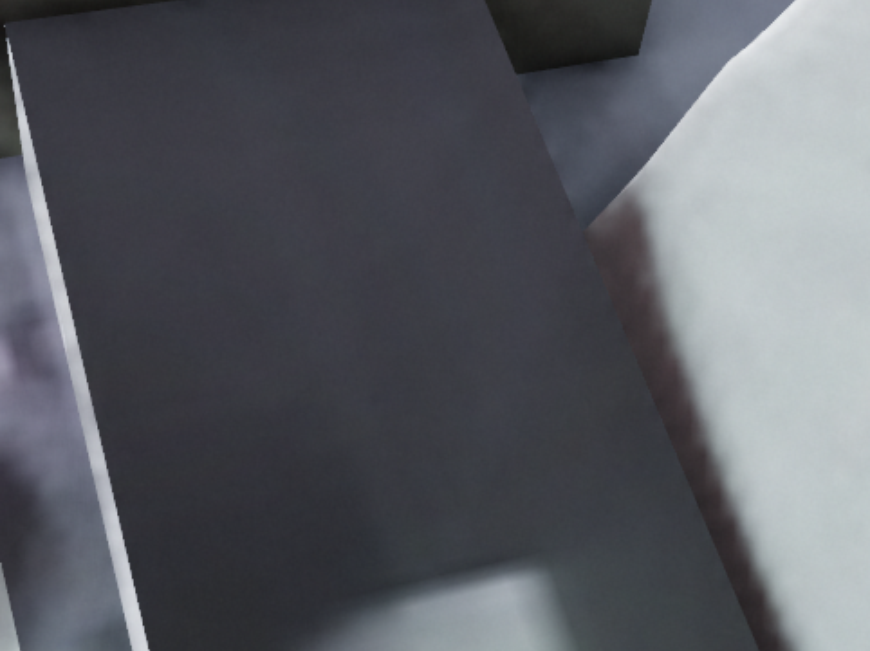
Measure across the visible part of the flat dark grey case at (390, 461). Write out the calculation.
Actual span ≈ 13.8 cm
Edge pixels: (105, 526), (654, 402)
Span in the image = sqrt((654 - 105)^2 + (526 - 402)^2) = 563 px
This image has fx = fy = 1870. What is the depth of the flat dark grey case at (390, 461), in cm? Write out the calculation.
Depth = focal length * actual span / span in the image = 1870 * 13.8 / 563 = 45.8 cm
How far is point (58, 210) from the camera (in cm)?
48.3
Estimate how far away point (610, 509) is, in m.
0.455
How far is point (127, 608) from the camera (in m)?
0.472
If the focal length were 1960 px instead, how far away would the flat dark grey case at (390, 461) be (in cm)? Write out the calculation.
Depth = focal length * actual span / span in the image = 1960 * 13.8 / 563 = 48.0 cm
